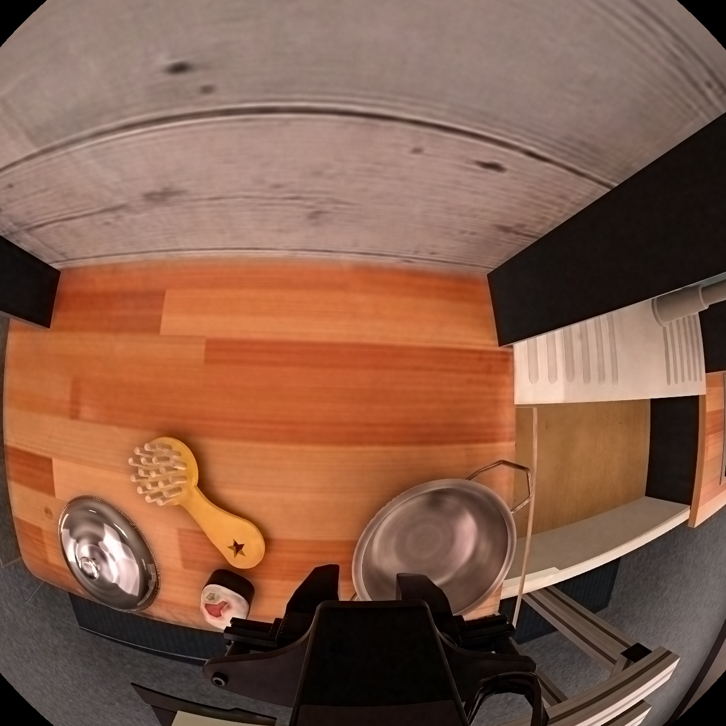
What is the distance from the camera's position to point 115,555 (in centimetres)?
14.1

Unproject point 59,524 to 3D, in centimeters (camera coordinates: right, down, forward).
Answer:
(-21.8, 11.7, 14.4)

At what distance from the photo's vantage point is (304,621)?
0.083 m

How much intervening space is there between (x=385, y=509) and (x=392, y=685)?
0.114m

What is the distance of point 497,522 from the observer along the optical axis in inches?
6.54

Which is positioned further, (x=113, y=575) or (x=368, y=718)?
(x=113, y=575)

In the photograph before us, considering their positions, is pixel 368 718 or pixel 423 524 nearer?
pixel 368 718

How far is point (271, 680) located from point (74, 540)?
0.186m

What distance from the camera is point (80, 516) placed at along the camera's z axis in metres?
0.142

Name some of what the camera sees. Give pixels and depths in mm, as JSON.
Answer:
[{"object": "yellow brush", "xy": [166, 463], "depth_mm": 157}, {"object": "sushi", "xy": [221, 597], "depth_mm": 140}, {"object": "silver pot lid", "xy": [121, 551], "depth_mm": 143}]

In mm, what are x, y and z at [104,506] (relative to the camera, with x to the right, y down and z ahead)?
(-166, 92, 152)

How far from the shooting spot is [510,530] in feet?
0.518

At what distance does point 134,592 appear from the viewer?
141 millimetres

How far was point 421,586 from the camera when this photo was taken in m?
0.104

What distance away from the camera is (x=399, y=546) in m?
0.177

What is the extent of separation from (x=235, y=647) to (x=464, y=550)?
15.2 cm

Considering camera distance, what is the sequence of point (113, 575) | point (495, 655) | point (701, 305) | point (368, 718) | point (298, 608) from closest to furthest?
1. point (368, 718)
2. point (495, 655)
3. point (298, 608)
4. point (113, 575)
5. point (701, 305)

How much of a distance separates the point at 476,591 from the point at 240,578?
0.142 m
